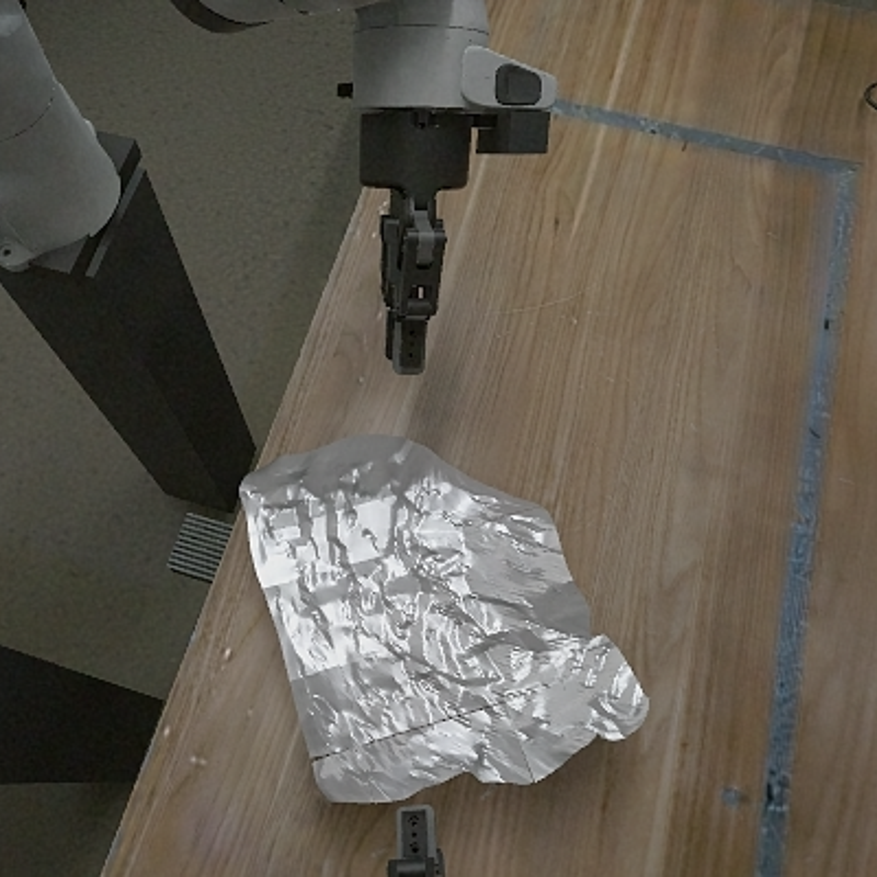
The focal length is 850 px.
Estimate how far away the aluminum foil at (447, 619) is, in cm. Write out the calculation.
True size ≈ 26.4 cm
Opposite edges: (395, 436), (493, 780)
Apparent size = √((493 − 395)² + (780 − 436)²) = 358 px
Distance from the camera = focal length × true size ÷ apparent size = 850 × 26.4 ÷ 358 = 62.7 cm
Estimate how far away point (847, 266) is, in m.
0.80
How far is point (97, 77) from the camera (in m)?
2.07
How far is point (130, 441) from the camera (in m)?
1.38
